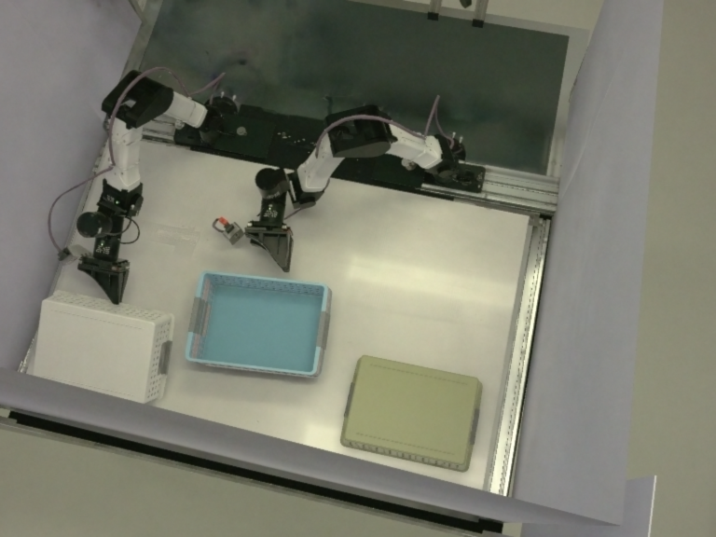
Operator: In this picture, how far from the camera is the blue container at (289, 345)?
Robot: Approx. 5.9 feet
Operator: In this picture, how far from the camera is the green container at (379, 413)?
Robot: Approx. 5.6 feet
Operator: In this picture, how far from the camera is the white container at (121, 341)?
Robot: Approx. 5.7 feet
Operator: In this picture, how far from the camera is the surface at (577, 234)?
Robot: Approx. 4.9 feet
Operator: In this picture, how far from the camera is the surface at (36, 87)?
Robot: Approx. 5.7 feet
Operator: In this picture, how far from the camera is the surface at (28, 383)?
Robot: Approx. 3.5 feet
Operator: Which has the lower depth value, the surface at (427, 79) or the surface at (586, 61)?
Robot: The surface at (586, 61)
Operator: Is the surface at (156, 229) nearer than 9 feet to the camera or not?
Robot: Yes
